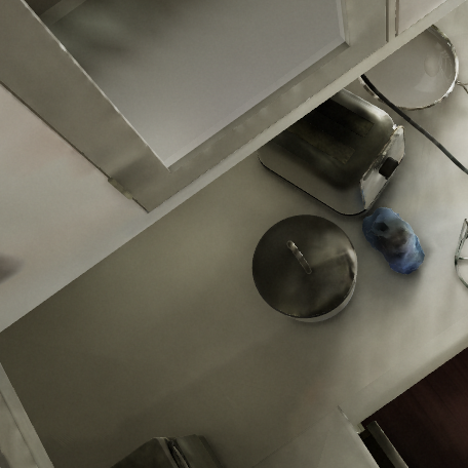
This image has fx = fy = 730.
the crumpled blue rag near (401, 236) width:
7 centimeters
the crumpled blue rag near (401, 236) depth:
124 centimeters
